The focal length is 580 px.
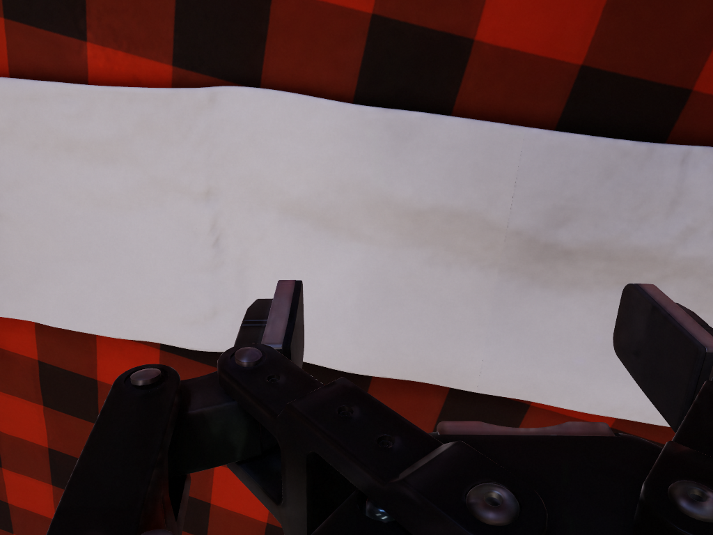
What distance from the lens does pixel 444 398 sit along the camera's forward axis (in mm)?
307

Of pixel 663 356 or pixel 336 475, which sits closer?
pixel 336 475

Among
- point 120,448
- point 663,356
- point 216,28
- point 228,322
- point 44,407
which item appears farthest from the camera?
point 44,407

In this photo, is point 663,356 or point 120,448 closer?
point 120,448

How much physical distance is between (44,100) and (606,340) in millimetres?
277

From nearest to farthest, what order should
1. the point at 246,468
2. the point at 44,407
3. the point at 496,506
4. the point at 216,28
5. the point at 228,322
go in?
the point at 496,506, the point at 246,468, the point at 216,28, the point at 228,322, the point at 44,407

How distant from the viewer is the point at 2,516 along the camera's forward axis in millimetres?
464

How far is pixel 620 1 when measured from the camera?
0.671ft

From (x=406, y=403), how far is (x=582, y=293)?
11.1cm

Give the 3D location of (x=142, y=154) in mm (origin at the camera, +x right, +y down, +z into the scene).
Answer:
(-98, -52, 268)

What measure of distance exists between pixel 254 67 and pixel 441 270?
120mm

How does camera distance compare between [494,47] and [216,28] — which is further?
[216,28]

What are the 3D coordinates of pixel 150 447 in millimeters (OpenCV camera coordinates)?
(-32, 28, 91)

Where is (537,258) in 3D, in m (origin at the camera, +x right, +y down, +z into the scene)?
(0.077, -0.004, 0.249)

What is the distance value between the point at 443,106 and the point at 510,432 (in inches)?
6.54

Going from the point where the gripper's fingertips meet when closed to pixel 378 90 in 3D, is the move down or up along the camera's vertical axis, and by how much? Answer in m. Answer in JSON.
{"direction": "up", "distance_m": 0.079}

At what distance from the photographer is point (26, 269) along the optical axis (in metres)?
0.324

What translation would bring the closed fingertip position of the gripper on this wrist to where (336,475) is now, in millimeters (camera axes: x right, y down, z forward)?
(-33, 29, -73)

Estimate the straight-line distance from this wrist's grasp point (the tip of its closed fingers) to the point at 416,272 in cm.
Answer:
9.8

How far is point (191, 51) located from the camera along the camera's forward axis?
248 millimetres

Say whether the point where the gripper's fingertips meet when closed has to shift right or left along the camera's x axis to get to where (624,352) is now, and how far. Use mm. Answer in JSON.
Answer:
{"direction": "right", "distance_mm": 42}

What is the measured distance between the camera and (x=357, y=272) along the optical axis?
27.7 centimetres

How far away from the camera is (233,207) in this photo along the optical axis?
27.4 cm

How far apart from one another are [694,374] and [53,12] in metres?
0.275

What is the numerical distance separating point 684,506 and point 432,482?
30 millimetres

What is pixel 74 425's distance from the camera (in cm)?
38.7

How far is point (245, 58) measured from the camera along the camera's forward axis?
0.244 meters
